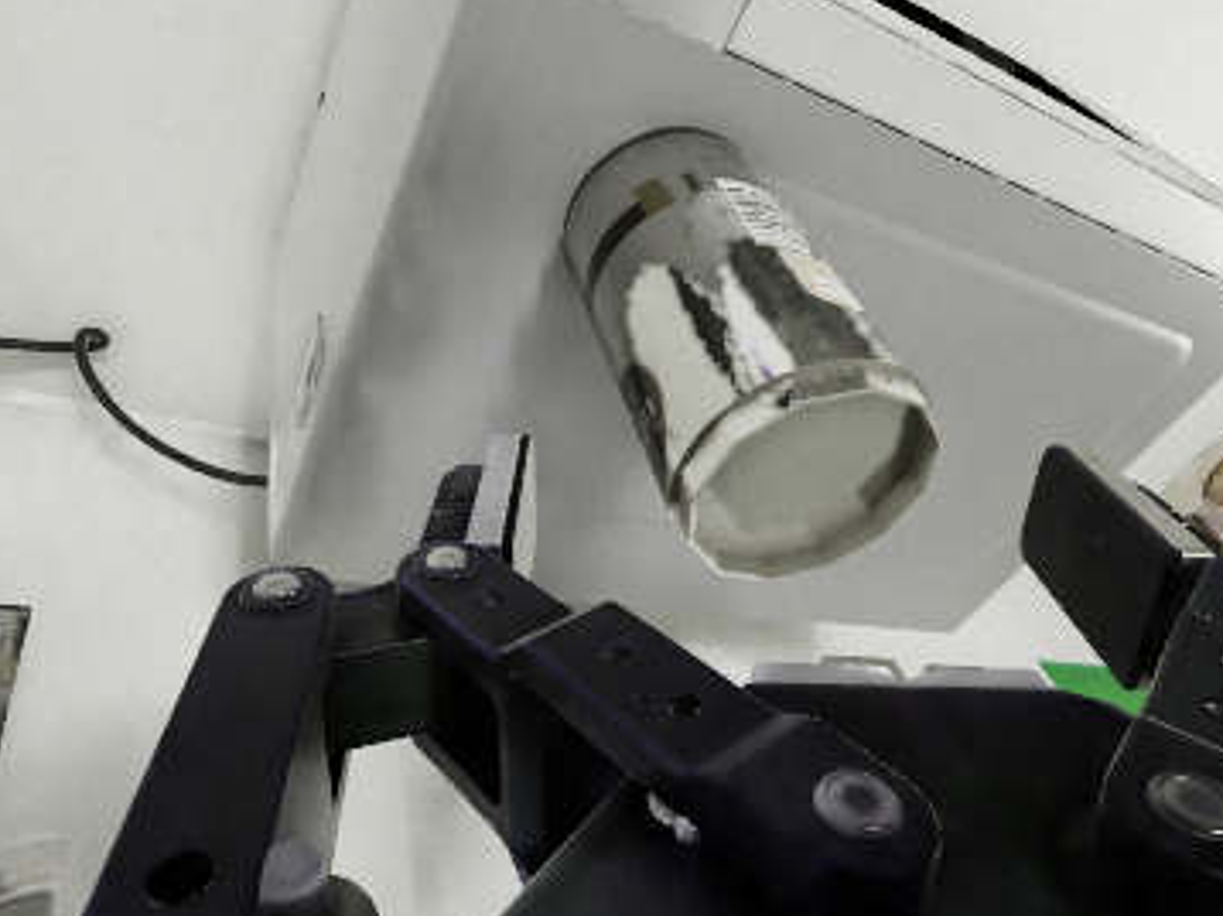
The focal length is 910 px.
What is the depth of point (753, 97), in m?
0.294
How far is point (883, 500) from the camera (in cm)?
25.2
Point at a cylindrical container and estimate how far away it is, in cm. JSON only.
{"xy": [719, 329], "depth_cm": 22.5}
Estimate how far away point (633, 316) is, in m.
0.251
